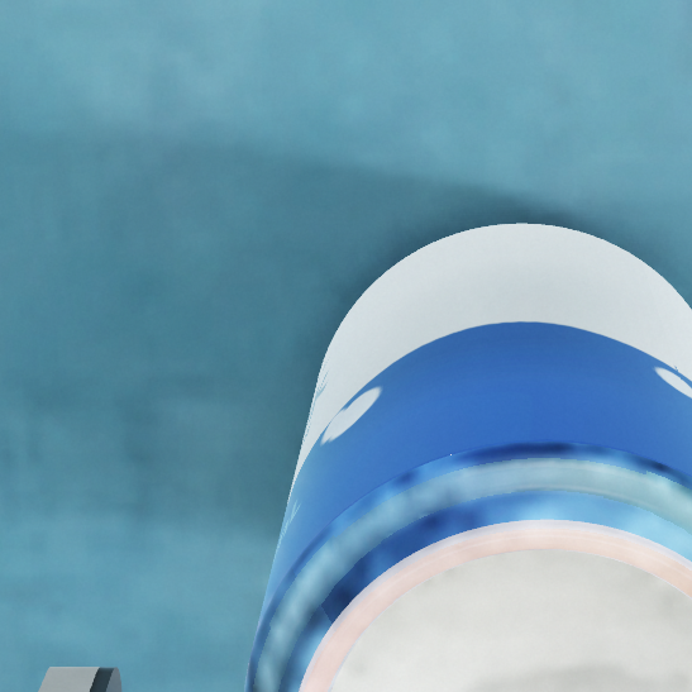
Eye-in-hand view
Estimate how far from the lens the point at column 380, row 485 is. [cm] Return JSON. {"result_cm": 19}
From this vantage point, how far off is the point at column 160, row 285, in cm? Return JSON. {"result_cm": 30}
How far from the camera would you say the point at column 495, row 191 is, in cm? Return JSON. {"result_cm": 29}
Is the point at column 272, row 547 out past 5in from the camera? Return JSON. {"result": true}
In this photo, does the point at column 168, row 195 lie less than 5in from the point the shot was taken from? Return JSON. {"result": false}
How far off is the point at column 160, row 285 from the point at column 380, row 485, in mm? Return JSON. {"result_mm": 114}
